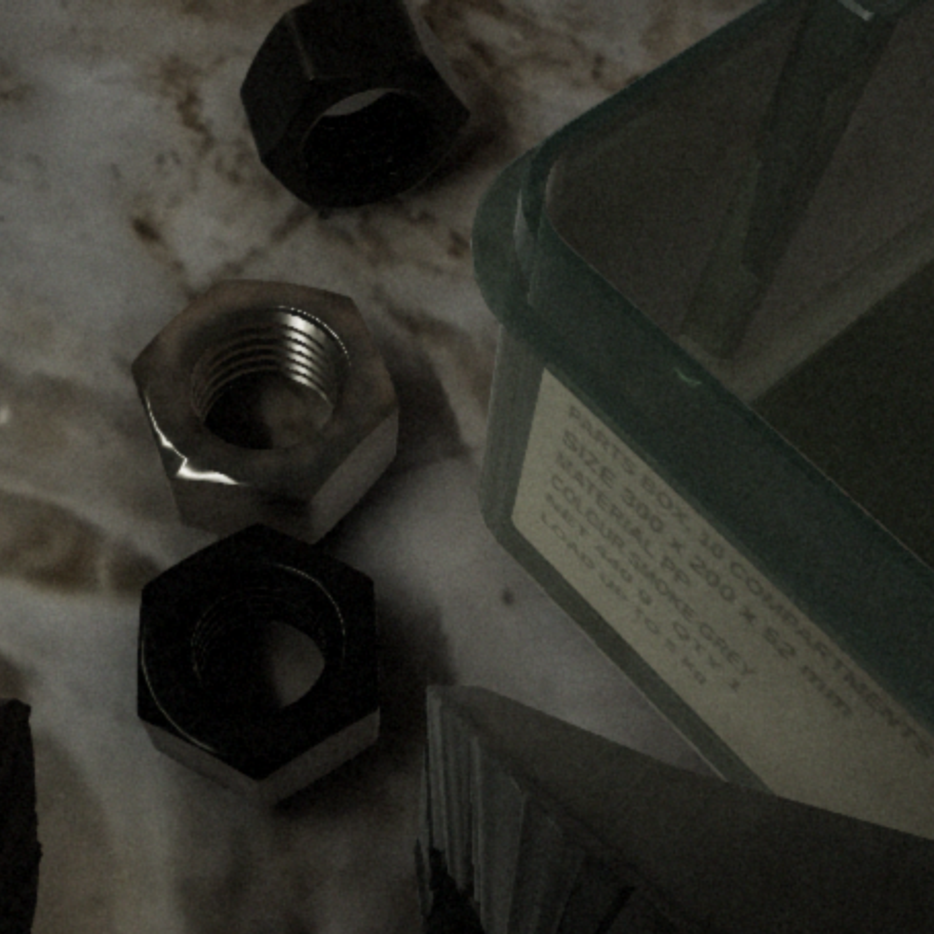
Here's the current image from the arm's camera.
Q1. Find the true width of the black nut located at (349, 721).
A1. 2.1cm

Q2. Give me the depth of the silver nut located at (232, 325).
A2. 12.8cm

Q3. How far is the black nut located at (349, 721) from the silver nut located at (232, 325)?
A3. 4.2cm

